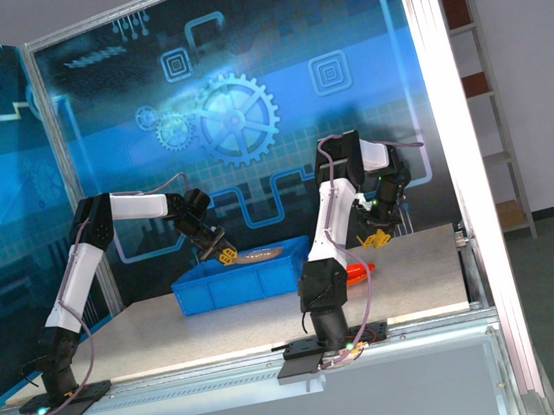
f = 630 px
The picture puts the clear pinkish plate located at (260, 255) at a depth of 5.5 feet.
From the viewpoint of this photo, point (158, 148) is 6.7 feet away.
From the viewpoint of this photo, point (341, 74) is 6.2 feet away.
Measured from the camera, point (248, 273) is 5.5 feet away.
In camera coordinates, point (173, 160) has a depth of 6.7 feet.
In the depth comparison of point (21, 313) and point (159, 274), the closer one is point (21, 313).
